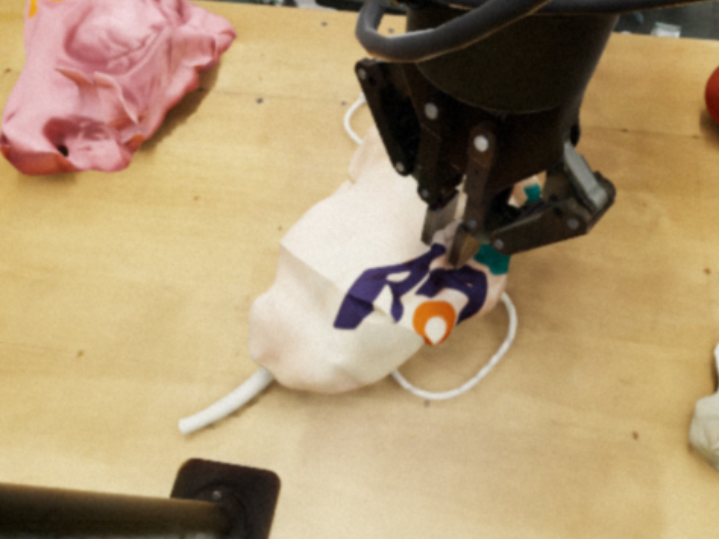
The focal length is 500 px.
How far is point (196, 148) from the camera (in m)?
0.51
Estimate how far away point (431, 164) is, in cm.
23.5
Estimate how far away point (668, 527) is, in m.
0.35
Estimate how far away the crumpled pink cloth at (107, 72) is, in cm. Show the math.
Physical size ~ 18.5 cm
Endpoints: (25, 1), (162, 120)
Apparent size = sqrt((162 - 25)**2 + (120 - 1)**2) = 181 px
Distance = focal length * physical size / apparent size = 500 * 18.5 / 181 = 51.1 cm
